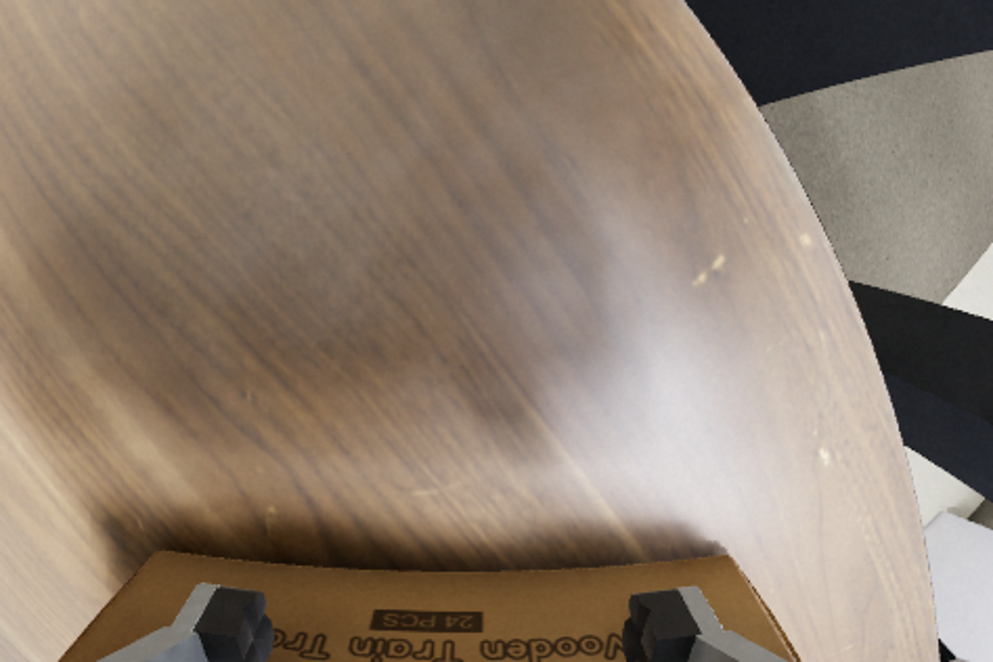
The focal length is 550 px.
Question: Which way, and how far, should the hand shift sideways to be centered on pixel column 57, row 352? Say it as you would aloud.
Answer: left by five inches

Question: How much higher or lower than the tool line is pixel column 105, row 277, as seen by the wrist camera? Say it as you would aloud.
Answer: up by three inches

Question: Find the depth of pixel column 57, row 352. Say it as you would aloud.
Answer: six inches

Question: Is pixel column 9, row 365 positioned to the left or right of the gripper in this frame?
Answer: left

